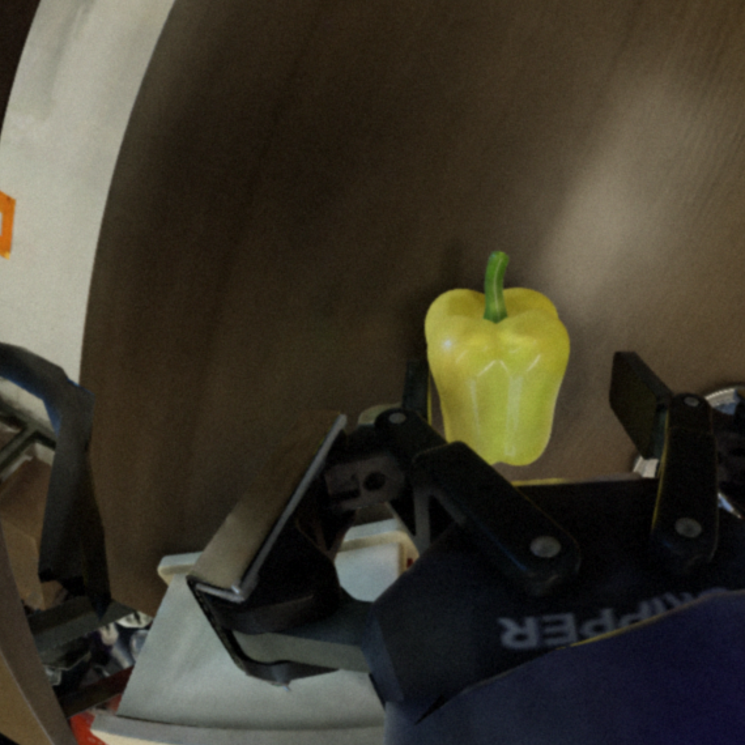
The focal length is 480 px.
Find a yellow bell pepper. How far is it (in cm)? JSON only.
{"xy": [486, 349], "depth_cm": 13.3}
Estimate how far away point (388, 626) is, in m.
0.07
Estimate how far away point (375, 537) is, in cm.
20.8
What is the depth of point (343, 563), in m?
0.20
